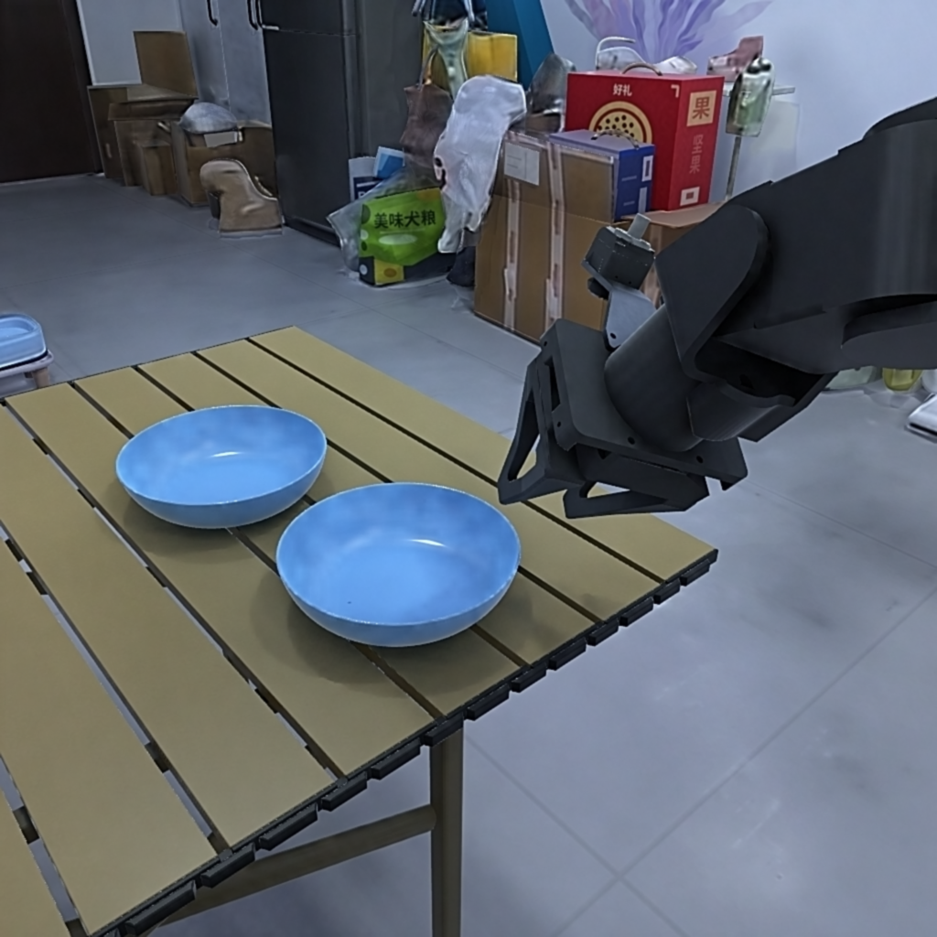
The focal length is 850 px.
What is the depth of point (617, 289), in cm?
41.7
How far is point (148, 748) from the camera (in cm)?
39.3
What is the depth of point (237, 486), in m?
0.573
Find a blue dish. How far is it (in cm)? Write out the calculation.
Pixel: (448, 555)
Edge pixels: (276, 564), (518, 564)
Apparent span = 518 - 276 = 242 px
Actual span ≈ 13.3 cm
Distance = focal length × actual span / apparent span = 850 × 13.3 / 242 = 46.7 cm
